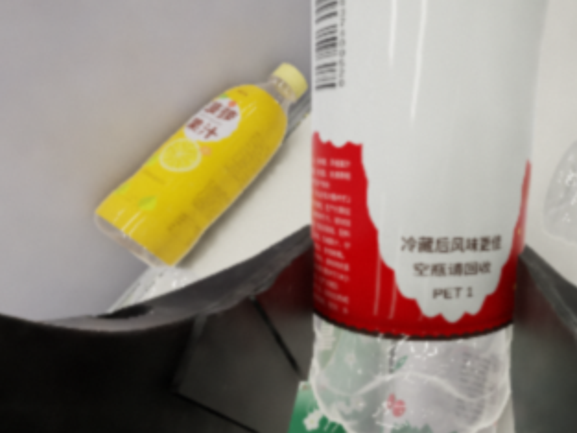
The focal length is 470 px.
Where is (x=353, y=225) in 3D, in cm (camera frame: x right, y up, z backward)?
(1.7, -0.2, -11.5)

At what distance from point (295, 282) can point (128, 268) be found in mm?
378

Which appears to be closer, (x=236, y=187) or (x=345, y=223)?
(x=345, y=223)

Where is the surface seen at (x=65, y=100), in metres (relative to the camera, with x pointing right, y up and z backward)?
(-0.142, 0.078, -0.389)

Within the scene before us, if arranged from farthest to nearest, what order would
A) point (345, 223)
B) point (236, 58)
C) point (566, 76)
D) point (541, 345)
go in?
1. point (236, 58)
2. point (566, 76)
3. point (345, 223)
4. point (541, 345)

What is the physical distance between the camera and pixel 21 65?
1.203ft

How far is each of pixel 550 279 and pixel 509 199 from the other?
0.02 m

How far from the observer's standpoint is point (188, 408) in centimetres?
8.2

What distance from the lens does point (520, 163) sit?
0.357 ft

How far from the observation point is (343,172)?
0.12 metres

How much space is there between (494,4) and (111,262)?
41.5 cm

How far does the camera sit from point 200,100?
1.474ft

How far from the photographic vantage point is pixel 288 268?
0.11 meters

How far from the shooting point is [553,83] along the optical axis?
36.6 cm

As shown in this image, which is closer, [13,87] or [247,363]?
[247,363]

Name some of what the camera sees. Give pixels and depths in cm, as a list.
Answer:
- yellow plastic bottle (190,170): 41.0 cm

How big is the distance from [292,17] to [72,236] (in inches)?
10.54

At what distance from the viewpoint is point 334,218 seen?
0.12m
